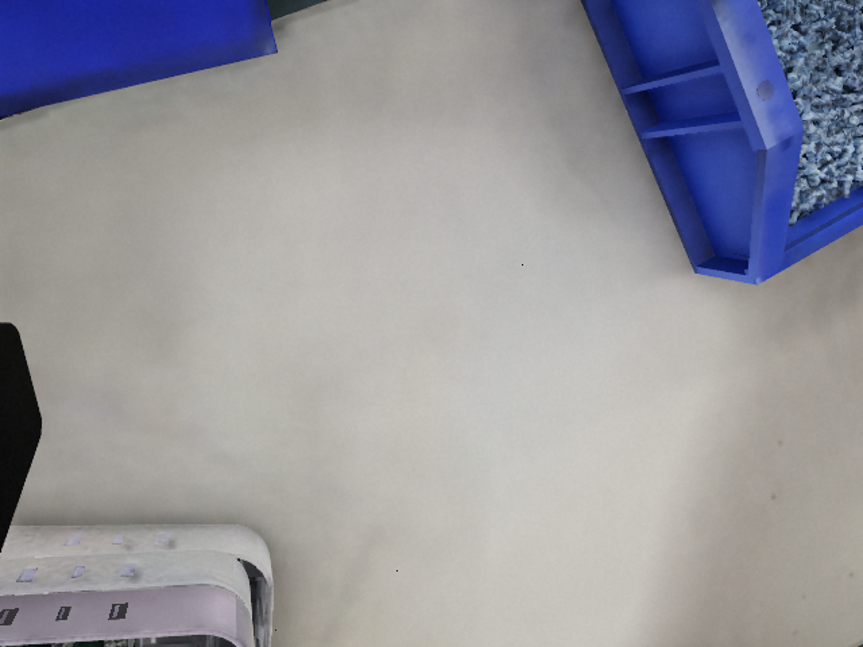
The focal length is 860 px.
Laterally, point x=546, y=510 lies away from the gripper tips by 1.4in right.
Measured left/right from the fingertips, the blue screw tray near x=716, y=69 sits 2.8in right.
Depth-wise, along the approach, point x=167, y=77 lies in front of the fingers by 7.0in.
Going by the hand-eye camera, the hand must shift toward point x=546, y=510 down.
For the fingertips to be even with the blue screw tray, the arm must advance 6.0in.
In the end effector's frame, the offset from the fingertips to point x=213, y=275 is 2.9in left, 2.5in down and 6.4in forward.
